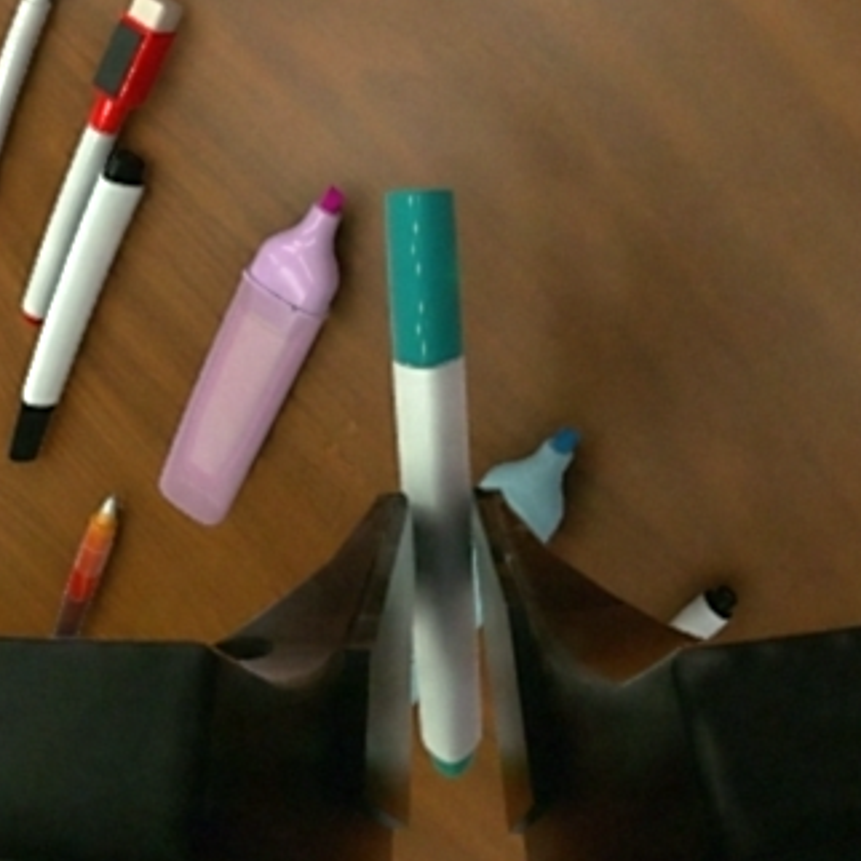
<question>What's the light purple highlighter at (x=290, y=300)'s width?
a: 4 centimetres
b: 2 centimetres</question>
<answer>b</answer>
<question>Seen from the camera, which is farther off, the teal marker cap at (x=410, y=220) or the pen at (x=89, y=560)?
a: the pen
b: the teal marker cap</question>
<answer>a</answer>
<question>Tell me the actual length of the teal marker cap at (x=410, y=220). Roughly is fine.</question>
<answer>3 centimetres.</answer>
